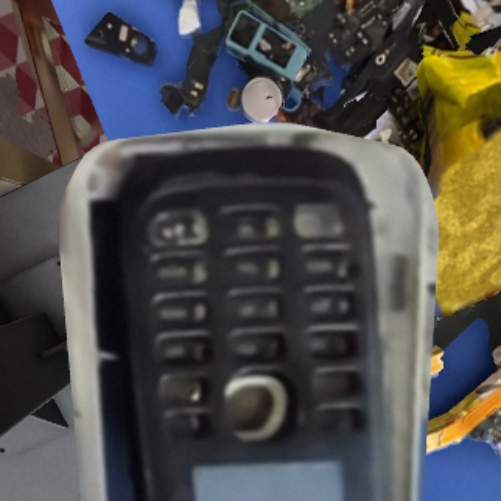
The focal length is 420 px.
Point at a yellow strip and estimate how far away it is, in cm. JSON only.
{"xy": [489, 209], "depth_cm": 15.2}
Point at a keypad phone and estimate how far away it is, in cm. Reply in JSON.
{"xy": [251, 283], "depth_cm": 7.5}
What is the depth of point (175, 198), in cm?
7.3
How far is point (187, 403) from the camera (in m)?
0.078
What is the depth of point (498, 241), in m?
0.153
